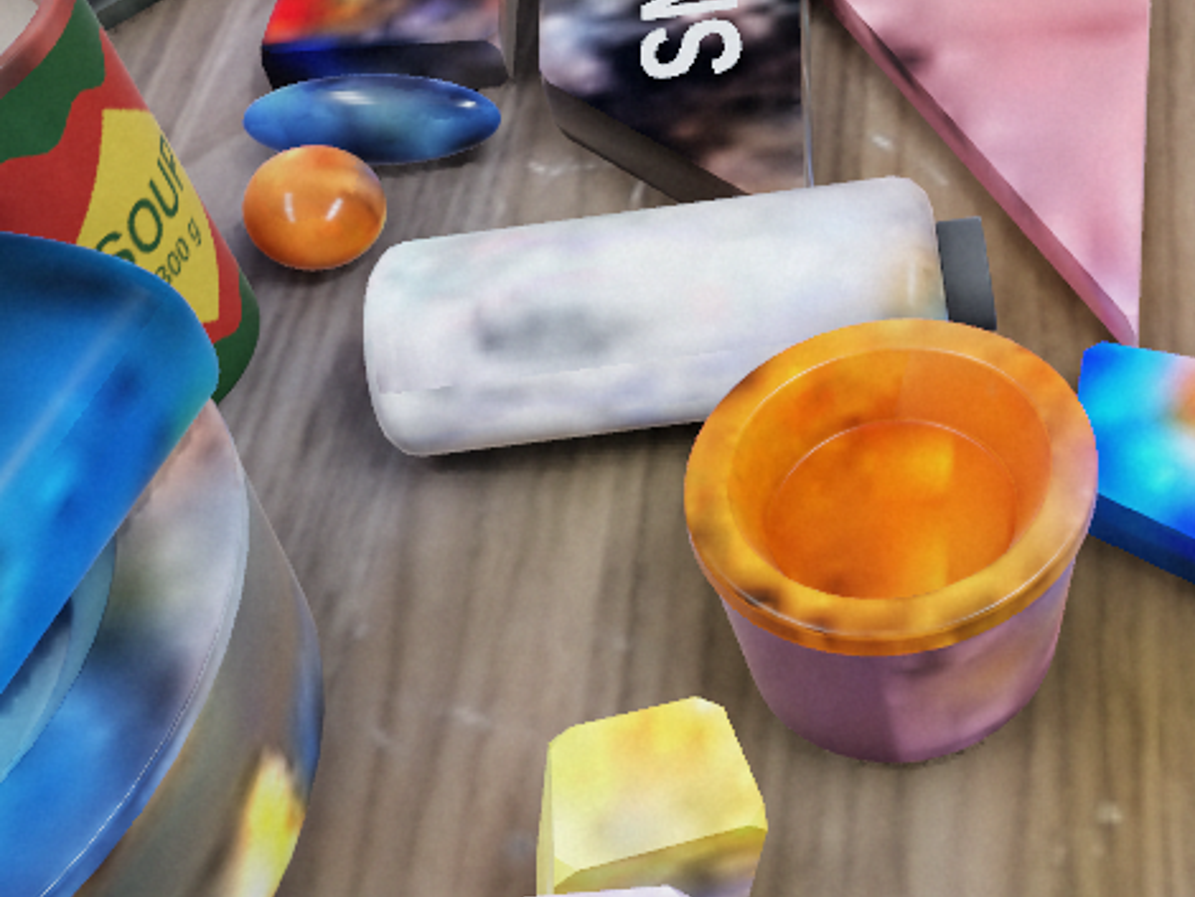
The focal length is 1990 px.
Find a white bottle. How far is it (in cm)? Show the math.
Pixel: (784, 280)
Edges: (366, 356), (988, 272)
Size in the image = √((988 - 366)² + (356 - 272)²) = 628 px
True size ≈ 11.3 cm
Distance = focal length × true size / size in the image = 1990 × 11.3 / 628 = 35.8 cm
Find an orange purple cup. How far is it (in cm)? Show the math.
Pixel: (942, 570)
Edges: (818, 746), (937, 320)
Size in the image = √((937 - 818)² + (746 - 320)²) = 442 px
True size ≈ 7.1 cm
Distance = focal length × true size / size in the image = 1990 × 7.1 / 442 = 32.0 cm
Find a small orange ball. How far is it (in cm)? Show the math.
Pixel: (331, 229)
Edges: (242, 207), (385, 207)
Size in the image = 385 - 242 = 143 px
True size ≈ 2.9 cm
Distance = focal length × true size / size in the image = 1990 × 2.9 / 143 = 40.4 cm
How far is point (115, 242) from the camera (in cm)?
36.1
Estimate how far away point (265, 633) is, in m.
0.312
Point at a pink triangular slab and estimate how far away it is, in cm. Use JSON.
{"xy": [1003, 21], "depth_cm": 43.1}
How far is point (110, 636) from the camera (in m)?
0.293
